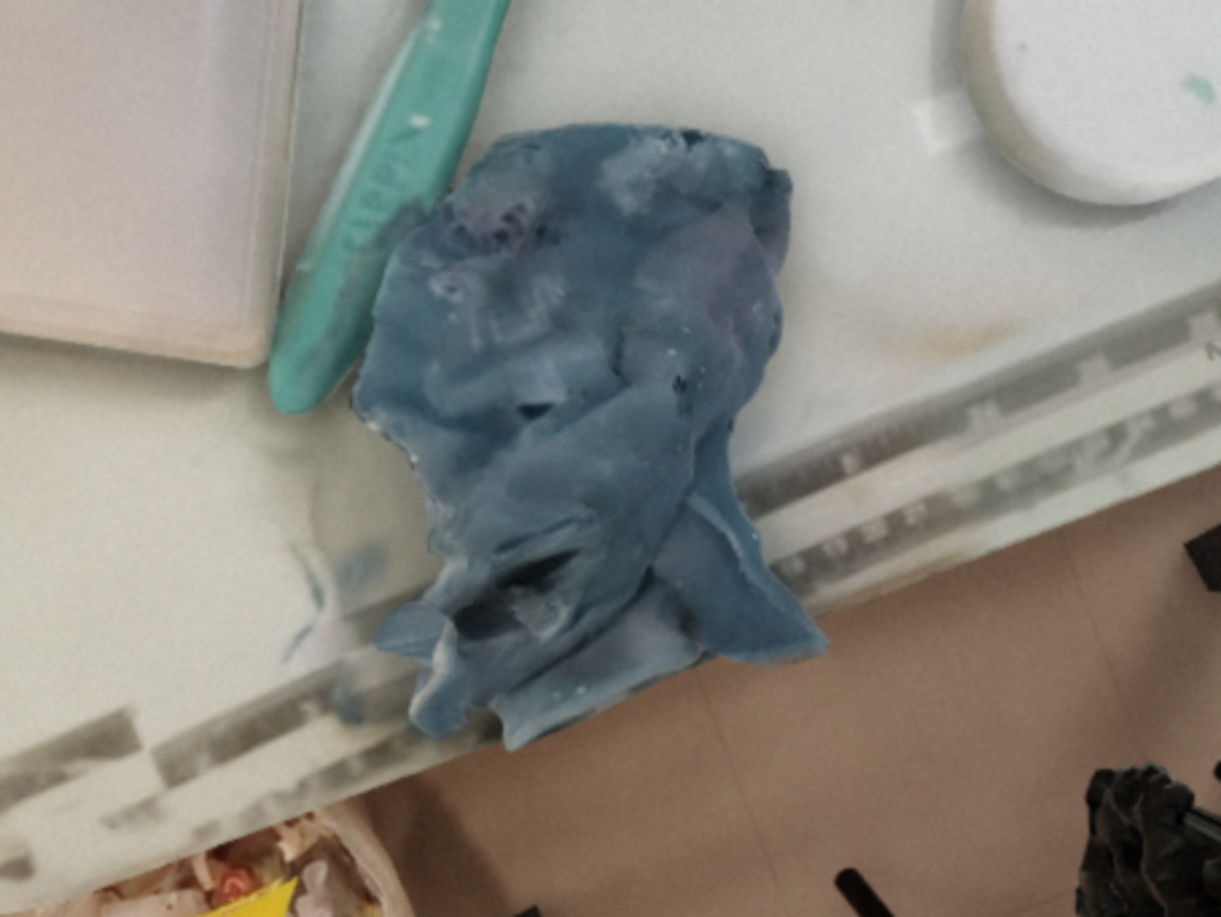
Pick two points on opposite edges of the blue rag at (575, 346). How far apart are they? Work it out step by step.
Real span ~ 11.6 cm
Endpoints: (557, 126), (605, 709)
Span in the image = sqrt((605 - 557)**2 + (709 - 126)**2) = 585 px
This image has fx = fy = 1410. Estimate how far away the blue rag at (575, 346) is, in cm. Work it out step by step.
Depth = focal length * real span / span in the image = 1410 * 11.6 / 585 = 28.0 cm
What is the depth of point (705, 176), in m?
0.284
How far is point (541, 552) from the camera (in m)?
0.258
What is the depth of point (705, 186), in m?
0.284
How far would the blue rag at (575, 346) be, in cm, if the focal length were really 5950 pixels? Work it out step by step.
Depth = focal length * real span / span in the image = 5950 * 11.6 / 585 = 118.0 cm
